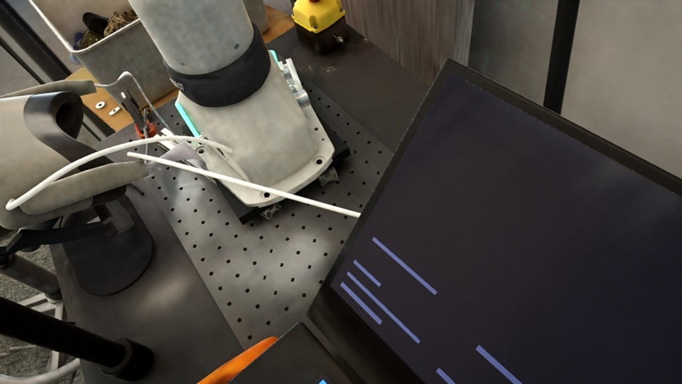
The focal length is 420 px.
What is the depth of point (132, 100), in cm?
69.6
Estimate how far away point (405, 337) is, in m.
0.301
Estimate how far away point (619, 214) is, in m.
0.215
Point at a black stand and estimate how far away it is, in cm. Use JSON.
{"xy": [90, 251], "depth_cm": 58.2}
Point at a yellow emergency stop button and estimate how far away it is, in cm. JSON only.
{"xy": [316, 21], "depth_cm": 70.3}
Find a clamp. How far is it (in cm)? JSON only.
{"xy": [137, 118], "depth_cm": 67.7}
